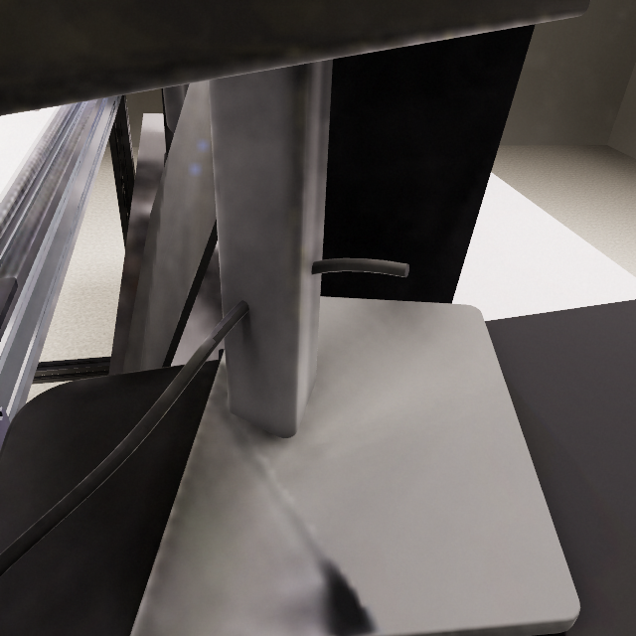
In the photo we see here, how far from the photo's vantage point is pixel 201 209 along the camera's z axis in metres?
0.384

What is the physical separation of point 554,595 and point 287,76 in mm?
207

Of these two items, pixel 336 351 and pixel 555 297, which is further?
pixel 555 297

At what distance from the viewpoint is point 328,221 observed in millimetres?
613

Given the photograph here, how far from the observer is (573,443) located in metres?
0.295

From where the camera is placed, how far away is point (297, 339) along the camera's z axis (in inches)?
9.28

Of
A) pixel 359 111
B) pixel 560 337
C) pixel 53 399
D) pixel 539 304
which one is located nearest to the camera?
pixel 53 399

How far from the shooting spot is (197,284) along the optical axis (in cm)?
33.4

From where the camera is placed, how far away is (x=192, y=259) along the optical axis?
1.183ft

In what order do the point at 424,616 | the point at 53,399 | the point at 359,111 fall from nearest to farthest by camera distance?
the point at 424,616
the point at 53,399
the point at 359,111

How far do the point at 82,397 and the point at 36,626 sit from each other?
0.124 meters

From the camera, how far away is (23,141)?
61.9 centimetres

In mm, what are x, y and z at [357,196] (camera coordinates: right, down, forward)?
(40, -123, 561)

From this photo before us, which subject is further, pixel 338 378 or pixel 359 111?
pixel 359 111

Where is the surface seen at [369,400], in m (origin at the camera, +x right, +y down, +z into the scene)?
(0.027, 0.043, 0.291)

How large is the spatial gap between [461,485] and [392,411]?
0.172 ft

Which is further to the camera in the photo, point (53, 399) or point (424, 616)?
point (53, 399)

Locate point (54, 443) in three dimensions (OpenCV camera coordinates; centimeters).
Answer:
(-12.9, 6.1, 27.2)

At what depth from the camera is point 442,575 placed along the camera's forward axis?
8.31 inches

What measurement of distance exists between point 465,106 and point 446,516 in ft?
1.059

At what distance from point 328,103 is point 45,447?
0.679ft

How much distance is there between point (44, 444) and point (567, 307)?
81.3 cm

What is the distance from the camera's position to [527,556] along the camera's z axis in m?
0.220
